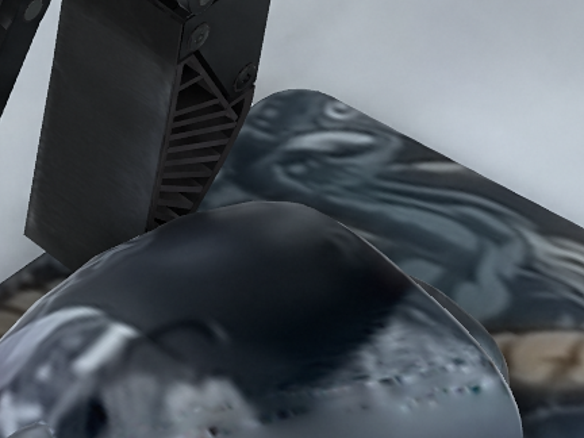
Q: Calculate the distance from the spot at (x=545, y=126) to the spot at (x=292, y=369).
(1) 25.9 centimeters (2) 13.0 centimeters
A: 2
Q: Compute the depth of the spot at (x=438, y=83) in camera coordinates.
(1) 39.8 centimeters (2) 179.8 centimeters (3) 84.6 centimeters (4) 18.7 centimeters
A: 3
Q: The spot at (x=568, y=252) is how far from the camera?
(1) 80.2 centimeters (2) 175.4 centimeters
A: 1
